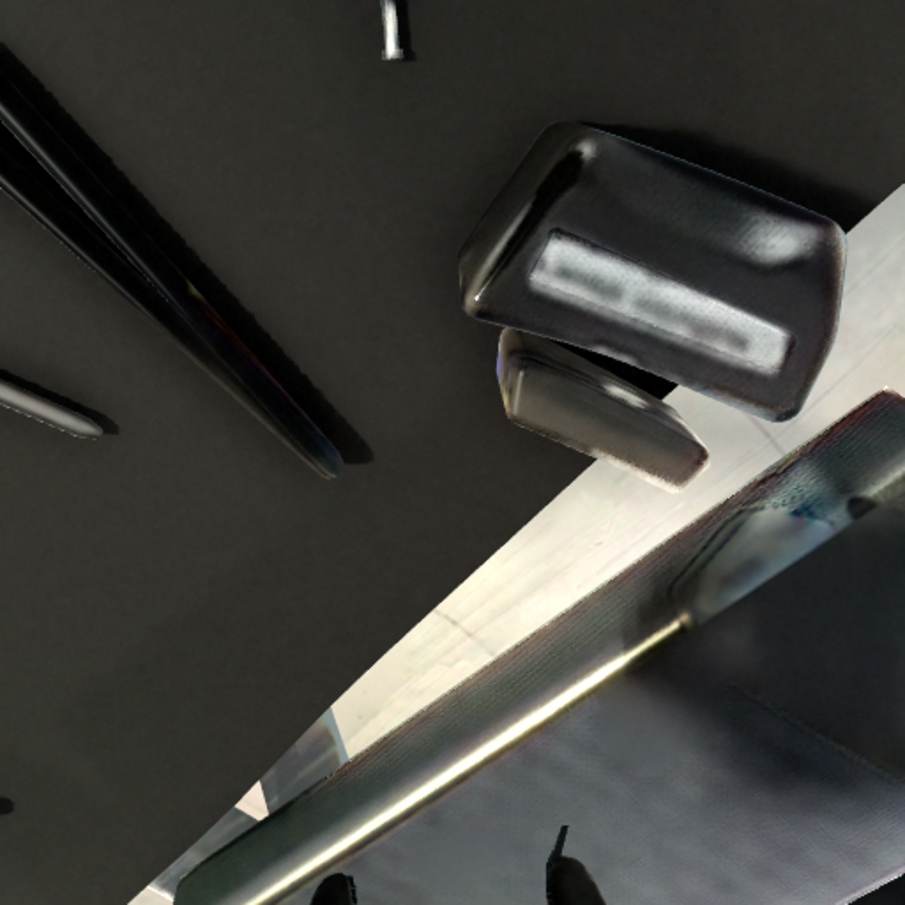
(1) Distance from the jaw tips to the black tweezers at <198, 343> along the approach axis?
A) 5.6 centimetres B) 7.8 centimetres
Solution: B
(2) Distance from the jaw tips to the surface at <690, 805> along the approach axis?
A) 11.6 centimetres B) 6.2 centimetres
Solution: B
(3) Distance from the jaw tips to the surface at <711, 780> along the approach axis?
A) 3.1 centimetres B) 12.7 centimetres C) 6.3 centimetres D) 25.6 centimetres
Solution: C
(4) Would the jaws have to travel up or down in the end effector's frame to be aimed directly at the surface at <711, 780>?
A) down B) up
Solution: A
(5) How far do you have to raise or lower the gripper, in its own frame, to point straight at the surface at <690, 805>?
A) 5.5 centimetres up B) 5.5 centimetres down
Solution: B
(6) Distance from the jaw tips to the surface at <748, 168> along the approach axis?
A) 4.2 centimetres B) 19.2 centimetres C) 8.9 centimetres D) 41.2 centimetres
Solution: C
